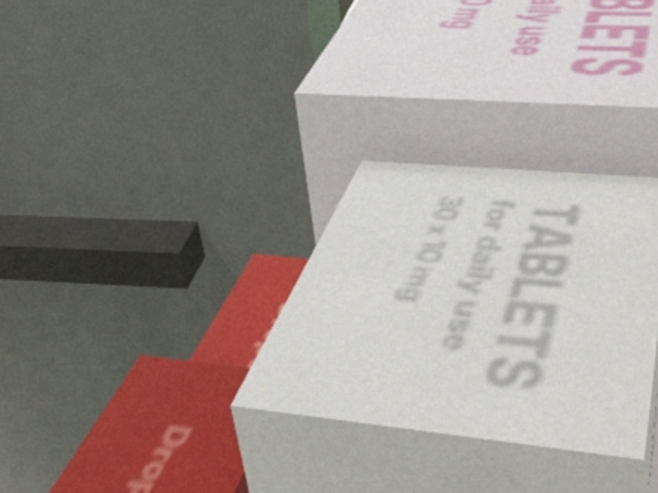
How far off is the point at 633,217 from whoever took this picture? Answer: approximately 184 millimetres
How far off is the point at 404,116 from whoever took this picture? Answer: approximately 206 millimetres
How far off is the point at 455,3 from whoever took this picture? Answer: approximately 237 millimetres
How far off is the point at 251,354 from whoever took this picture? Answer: approximately 270 millimetres
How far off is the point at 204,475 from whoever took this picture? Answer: approximately 204 millimetres
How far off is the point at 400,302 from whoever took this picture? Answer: approximately 172 millimetres
